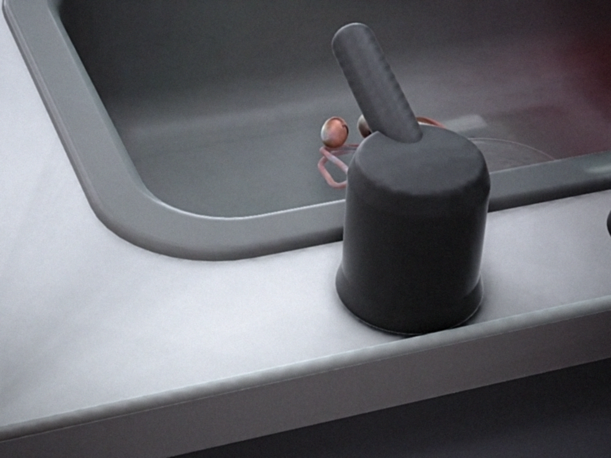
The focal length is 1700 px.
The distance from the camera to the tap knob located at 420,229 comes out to 41.2 centimeters.
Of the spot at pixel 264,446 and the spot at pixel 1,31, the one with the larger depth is the spot at pixel 1,31.
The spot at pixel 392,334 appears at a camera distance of 43.1 centimeters.
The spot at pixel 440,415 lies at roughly 46.1 centimeters from the camera.
